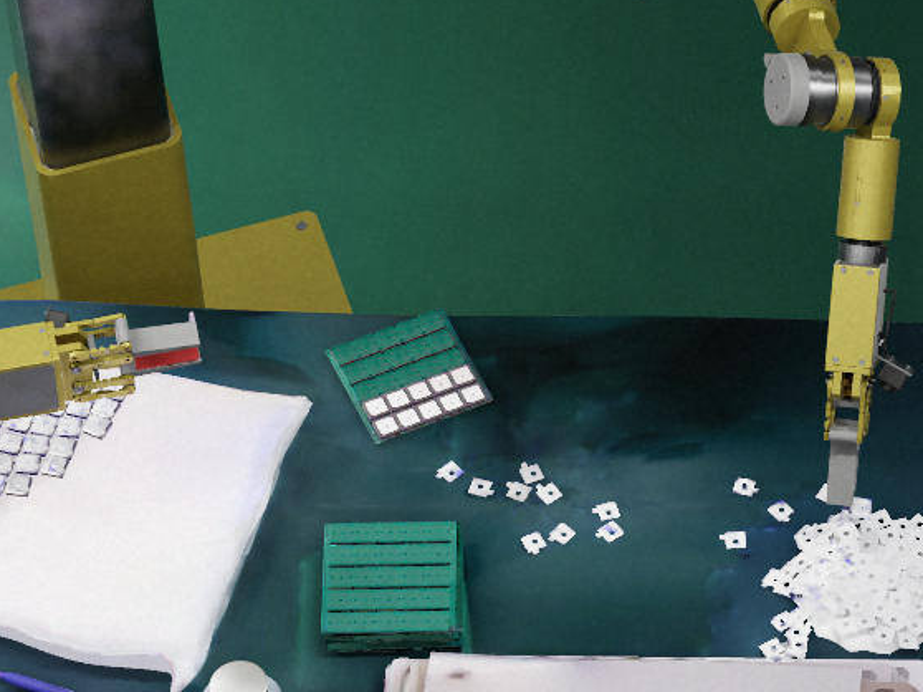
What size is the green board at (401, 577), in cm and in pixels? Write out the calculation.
Physical size ~ 11.8 cm
Edge pixels: (322, 577), (456, 577)
Apparent size = 456 - 322 = 134 px
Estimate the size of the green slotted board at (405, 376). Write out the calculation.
Physical size ~ 11.7 cm
Edge pixels: (350, 397), (467, 353)
Apparent size = sqrt((467 - 350)**2 + (397 - 353)**2) = 125 px
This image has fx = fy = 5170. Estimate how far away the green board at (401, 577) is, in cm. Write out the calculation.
Depth = focal length * physical size / apparent size = 5170 * 11.8 / 134 = 455.3 cm
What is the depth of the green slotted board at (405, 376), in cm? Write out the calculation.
Depth = focal length * physical size / apparent size = 5170 * 11.7 / 125 = 483.9 cm
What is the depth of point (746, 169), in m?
5.88
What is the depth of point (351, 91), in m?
6.00
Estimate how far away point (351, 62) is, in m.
6.03
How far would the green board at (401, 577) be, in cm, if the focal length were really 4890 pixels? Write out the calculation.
Depth = focal length * physical size / apparent size = 4890 * 11.8 / 134 = 430.6 cm
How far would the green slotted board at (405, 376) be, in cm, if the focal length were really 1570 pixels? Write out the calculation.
Depth = focal length * physical size / apparent size = 1570 * 11.7 / 125 = 147.0 cm
